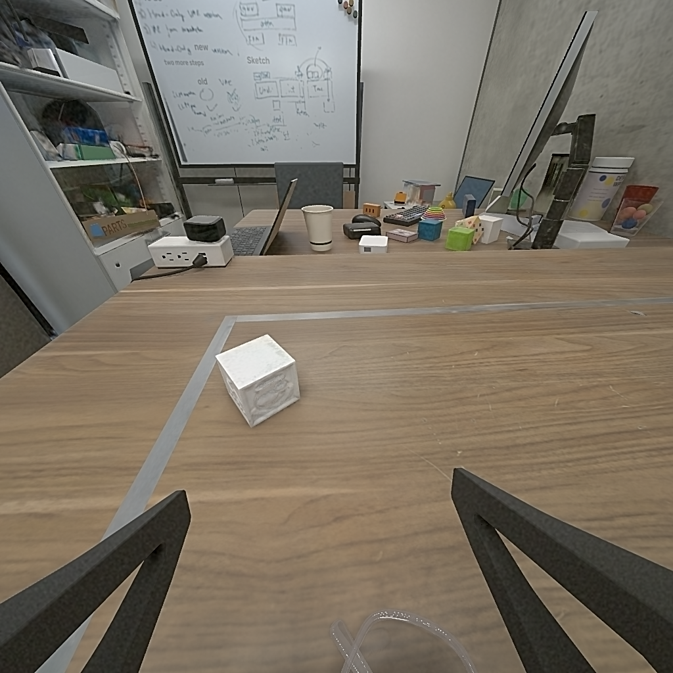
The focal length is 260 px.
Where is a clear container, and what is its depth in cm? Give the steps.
Position in the image: (629, 225)
Edge pixels: (621, 203), (644, 223)
Span in the image = sqrt((644 - 621)^2 + (223 - 203)^2) = 30 px
True span: about 9.2 cm
Distance from the camera = focal length * true span / span in the image = 260 * 9.2 / 30 = 79.7 cm
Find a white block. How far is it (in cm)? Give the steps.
Position in the image: (261, 365)
Edge pixels: (242, 344), (281, 409)
Span in the image = sqrt((281 - 242)^2 + (409 - 344)^2) = 76 px
True span: about 7.2 cm
Distance from the camera = focal length * true span / span in the image = 260 * 7.2 / 76 = 24.6 cm
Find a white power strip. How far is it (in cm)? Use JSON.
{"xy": [163, 253], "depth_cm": 51.6}
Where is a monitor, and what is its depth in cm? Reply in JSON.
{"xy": [561, 81], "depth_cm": 65.2}
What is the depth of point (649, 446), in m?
0.220
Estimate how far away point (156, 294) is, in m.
0.446
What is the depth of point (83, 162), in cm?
122.5
